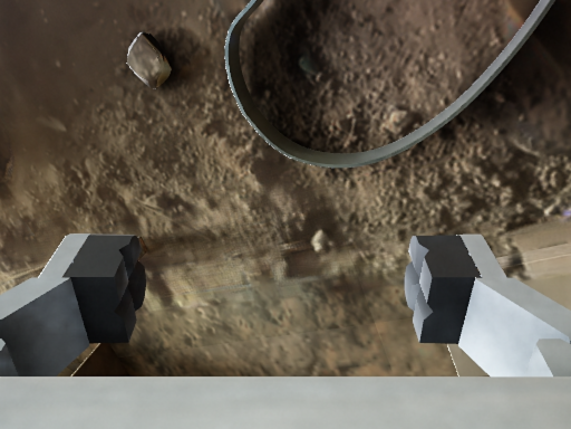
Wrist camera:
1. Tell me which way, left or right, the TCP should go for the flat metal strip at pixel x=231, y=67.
left
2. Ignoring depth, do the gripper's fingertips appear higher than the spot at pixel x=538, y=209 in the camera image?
no
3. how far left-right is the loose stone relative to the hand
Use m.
0.110 left
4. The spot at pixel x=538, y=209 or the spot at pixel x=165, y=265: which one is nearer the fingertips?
spot at pixel x=538, y=209
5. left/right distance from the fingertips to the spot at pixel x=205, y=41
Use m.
0.061 left
